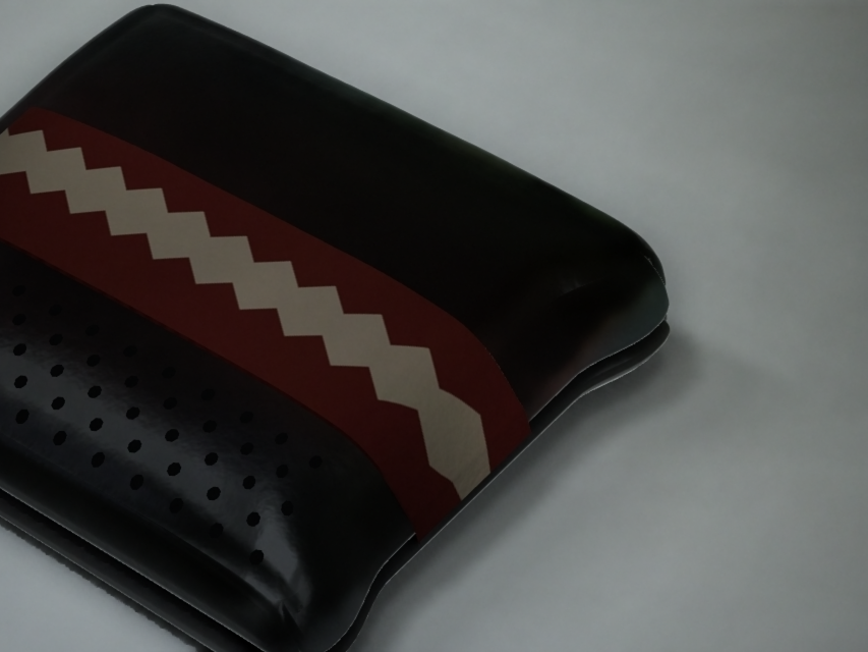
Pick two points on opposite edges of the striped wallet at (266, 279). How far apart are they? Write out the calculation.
True size ≈ 8.7 cm
Endpoints: (84, 569), (380, 99)
Apparent size = sqrt((380 - 84)^2 + (569 - 99)^2) = 555 px
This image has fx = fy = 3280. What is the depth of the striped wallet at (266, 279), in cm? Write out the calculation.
Distance = focal length * true size / apparent size = 3280 * 8.7 / 555 = 51.4 cm
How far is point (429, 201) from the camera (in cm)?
48.9
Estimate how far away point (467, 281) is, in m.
0.48
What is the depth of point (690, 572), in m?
0.47
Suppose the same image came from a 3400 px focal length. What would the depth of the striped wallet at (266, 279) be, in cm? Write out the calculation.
Distance = focal length * true size / apparent size = 3400 * 8.7 / 555 = 53.3 cm
